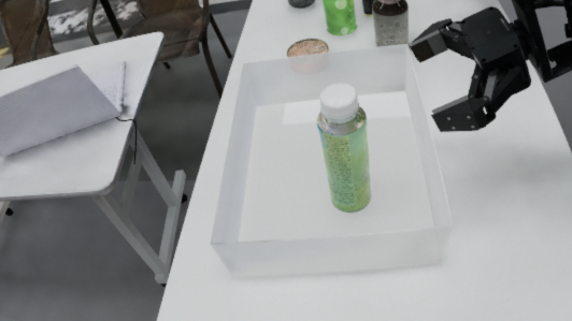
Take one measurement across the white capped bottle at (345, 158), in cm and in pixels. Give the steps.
Real size ≈ 5.4 cm
Edges: (323, 161), (369, 156)
Size in the image = √((369 − 323)² + (161 − 156)²) = 46 px
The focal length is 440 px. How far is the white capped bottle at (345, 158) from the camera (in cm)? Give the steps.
Distance = focal length × real size ÷ size in the image = 440 × 5.4 ÷ 46 = 51.7 cm
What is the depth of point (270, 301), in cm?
51.0
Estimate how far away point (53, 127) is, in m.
0.963
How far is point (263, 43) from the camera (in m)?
0.901
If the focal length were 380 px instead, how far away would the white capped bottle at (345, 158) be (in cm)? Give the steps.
Distance = focal length × real size ÷ size in the image = 380 × 5.4 ÷ 46 = 44.6 cm
